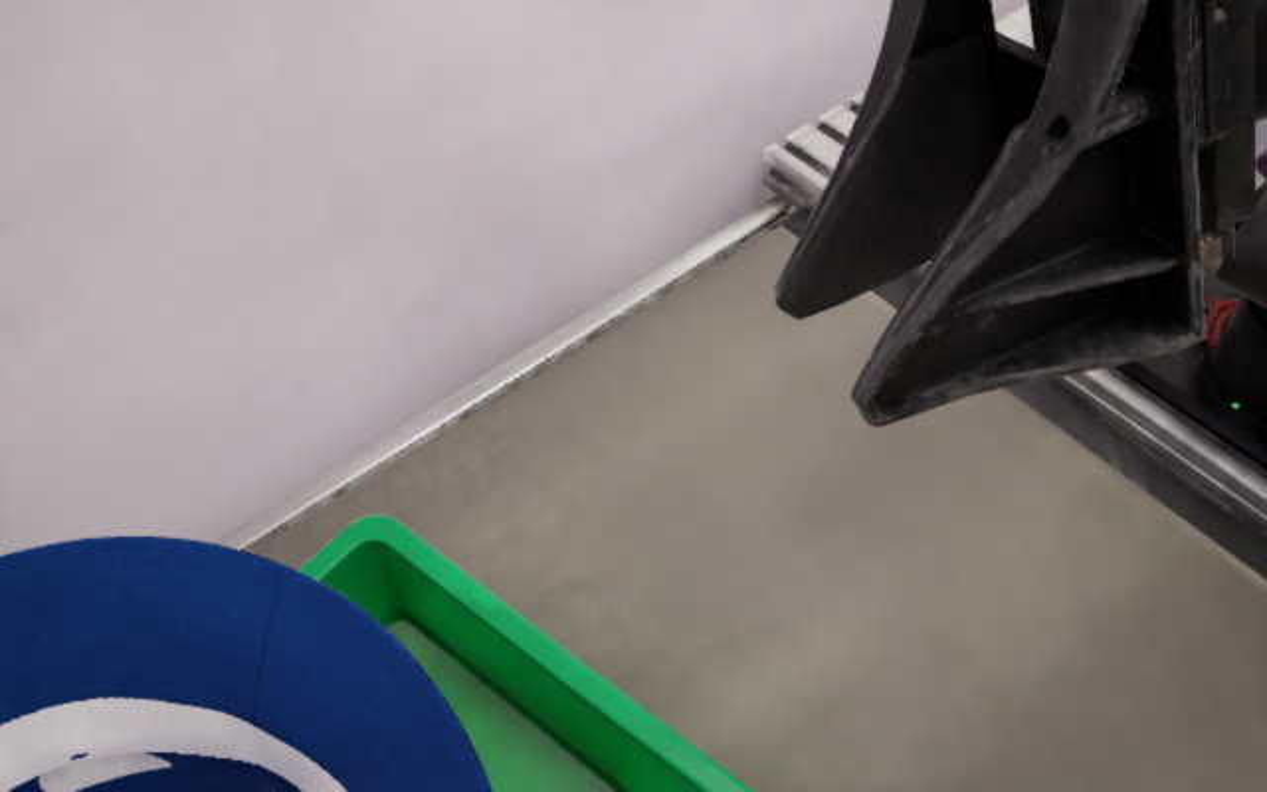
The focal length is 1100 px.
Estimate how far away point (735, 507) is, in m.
0.551
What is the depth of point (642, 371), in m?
0.610
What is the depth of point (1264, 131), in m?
0.697
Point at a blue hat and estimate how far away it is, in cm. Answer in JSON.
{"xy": [70, 781], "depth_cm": 33.7}
